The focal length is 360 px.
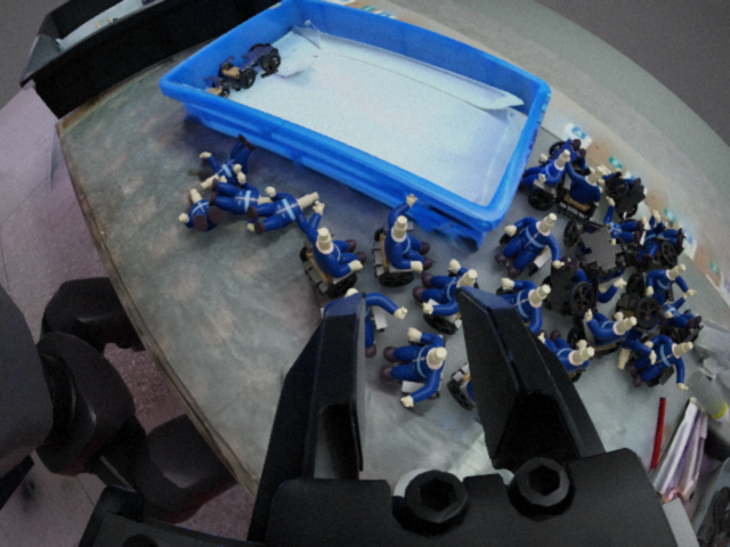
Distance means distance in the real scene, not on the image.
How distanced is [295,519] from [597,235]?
0.968 feet

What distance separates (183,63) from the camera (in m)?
0.31

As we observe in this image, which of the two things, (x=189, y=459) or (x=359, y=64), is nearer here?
(x=189, y=459)

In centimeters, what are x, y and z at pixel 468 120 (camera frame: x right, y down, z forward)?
(11.2, -16.6, 35.1)

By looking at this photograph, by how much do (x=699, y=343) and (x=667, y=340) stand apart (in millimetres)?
104

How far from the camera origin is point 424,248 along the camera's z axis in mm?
270

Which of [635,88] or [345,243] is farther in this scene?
[635,88]

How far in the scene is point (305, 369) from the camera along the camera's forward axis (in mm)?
72

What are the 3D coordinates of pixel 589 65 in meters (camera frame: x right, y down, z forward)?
(0.382, -0.355, 0.453)

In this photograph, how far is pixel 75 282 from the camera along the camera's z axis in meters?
0.35

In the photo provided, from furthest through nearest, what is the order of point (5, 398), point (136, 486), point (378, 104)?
point (378, 104), point (136, 486), point (5, 398)

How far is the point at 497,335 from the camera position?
0.227ft

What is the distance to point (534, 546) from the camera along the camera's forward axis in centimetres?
2.0

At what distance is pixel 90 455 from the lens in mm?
236

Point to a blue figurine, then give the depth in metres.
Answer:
(280, 213), 0.275 metres

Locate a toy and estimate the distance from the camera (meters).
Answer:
(643, 305), 0.227 meters

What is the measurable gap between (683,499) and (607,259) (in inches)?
9.65

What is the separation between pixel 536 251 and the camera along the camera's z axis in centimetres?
25.4

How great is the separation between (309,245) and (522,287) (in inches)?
6.11
